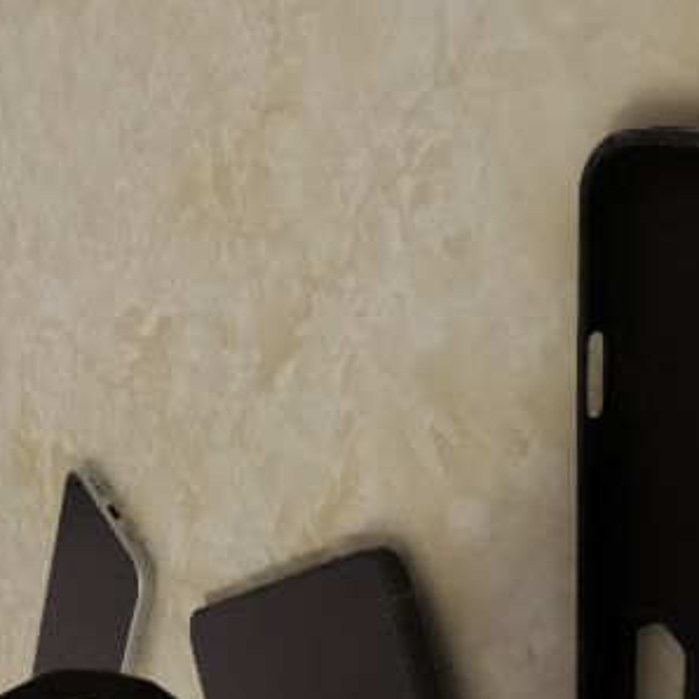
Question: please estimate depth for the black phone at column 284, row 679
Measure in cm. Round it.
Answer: 44 cm

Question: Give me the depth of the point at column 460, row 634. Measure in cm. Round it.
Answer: 37 cm

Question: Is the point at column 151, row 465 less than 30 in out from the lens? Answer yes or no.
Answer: yes

